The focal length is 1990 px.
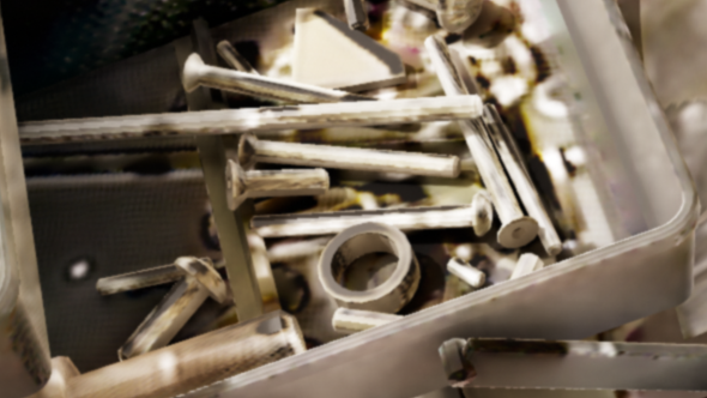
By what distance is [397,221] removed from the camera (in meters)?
0.352

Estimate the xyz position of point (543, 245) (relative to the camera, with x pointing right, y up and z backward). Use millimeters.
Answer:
(33, -8, -344)

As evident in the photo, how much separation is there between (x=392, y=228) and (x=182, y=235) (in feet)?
0.144

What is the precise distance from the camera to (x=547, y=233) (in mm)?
344

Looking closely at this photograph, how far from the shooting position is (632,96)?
0.336m

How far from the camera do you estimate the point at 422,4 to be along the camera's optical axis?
38.1cm

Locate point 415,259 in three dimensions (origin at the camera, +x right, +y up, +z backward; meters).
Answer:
(0.011, -0.011, -0.348)

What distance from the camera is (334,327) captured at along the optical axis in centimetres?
34.4

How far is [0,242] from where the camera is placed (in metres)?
0.293

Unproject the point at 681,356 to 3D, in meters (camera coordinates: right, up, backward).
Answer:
(0.054, -0.026, -0.324)

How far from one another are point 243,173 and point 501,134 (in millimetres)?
47

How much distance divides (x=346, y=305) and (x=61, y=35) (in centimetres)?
8.9

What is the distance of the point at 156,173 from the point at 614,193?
0.089m

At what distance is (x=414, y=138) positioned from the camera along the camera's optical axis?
369 mm

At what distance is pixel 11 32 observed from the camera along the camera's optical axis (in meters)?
0.389

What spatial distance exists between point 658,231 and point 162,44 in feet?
0.426

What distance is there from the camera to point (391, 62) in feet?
1.239
